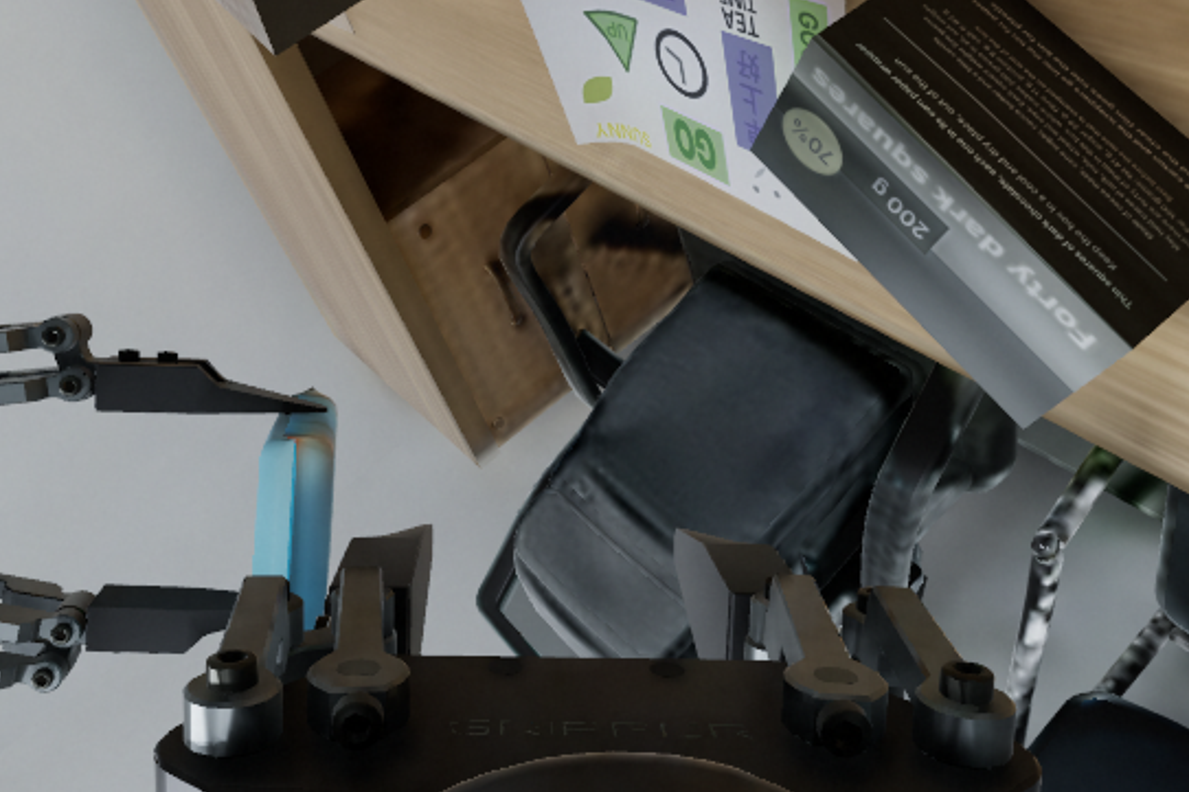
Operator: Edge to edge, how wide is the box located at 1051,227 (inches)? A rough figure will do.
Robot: approx. 5 inches
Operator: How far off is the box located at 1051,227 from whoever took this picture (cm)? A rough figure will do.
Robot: approx. 33 centimeters
